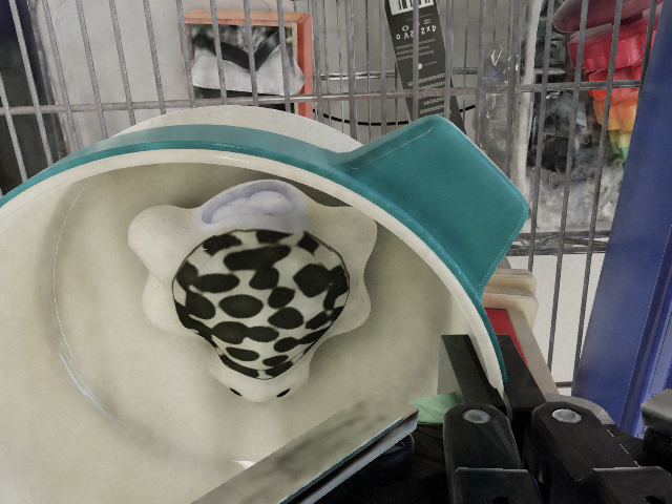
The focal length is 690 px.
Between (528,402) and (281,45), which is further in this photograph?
(281,45)

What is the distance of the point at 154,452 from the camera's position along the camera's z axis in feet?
0.710

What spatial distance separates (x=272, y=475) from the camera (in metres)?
0.101

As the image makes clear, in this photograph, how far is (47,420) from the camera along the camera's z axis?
19.1 cm

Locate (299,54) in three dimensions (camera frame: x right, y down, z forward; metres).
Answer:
(-0.040, -0.217, 0.761)

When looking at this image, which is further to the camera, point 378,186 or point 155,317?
point 155,317

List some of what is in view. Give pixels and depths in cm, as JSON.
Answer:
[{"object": "white turtle toy", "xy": [266, 328], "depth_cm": 17.3}]

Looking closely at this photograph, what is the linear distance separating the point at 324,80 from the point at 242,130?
0.913 m

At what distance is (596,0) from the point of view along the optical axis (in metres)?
0.749

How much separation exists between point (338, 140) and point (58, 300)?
9.8 cm

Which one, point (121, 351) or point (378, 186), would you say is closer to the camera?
point (378, 186)

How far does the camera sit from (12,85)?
808 millimetres

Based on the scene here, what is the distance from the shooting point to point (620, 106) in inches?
31.61

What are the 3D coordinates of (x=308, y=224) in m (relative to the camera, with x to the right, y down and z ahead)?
(-0.007, -0.007, 0.170)

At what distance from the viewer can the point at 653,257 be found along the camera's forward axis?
0.376 metres

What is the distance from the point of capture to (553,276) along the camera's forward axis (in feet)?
4.241

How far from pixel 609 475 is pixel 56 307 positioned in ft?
0.516

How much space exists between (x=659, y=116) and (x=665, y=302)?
0.366 ft
